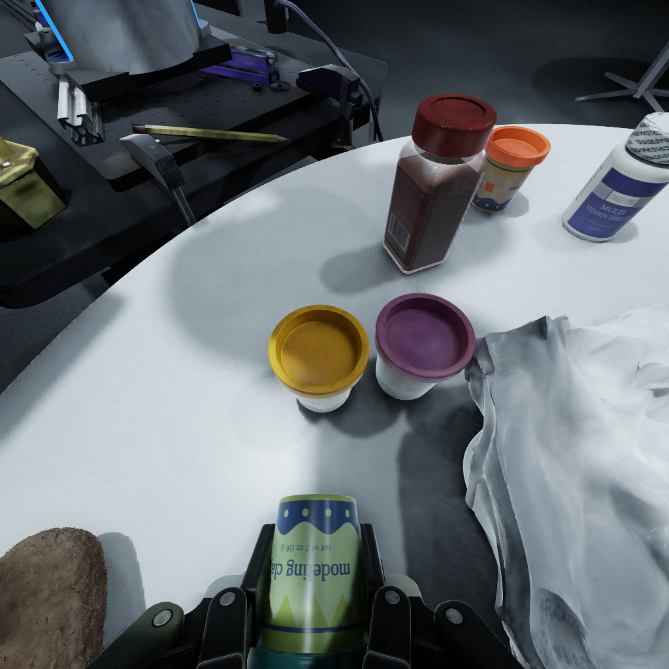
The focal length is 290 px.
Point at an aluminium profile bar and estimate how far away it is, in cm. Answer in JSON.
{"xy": [69, 110], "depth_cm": 28.9}
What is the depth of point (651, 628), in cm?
13.1
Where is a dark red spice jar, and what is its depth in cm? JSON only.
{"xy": [418, 199], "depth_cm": 18.6}
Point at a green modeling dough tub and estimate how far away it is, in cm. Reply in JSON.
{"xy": [323, 607], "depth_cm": 10.5}
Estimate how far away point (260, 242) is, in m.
0.261
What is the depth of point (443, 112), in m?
0.161
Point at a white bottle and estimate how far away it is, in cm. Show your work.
Position in the image: (630, 191)
Edge pixels: (591, 176), (638, 212)
Size in the image = √((638 - 591)² + (212 - 176)²) = 59 px
Real size ≈ 4.7 cm
Distance = focal length · real size / size in the image = 290 · 4.7 / 59 = 23.1 cm
